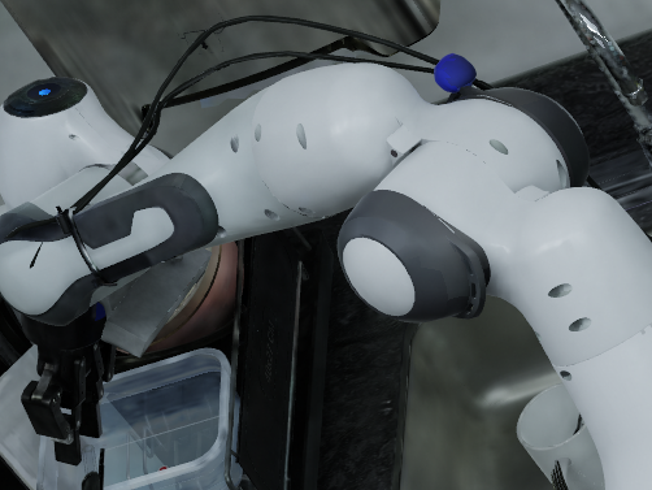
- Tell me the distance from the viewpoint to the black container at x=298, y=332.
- 4.58 m.
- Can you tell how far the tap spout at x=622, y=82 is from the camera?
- 4.33 m.
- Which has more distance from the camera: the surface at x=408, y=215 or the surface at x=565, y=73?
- The surface at x=565, y=73.
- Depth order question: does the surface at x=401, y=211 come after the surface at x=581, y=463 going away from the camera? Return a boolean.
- False
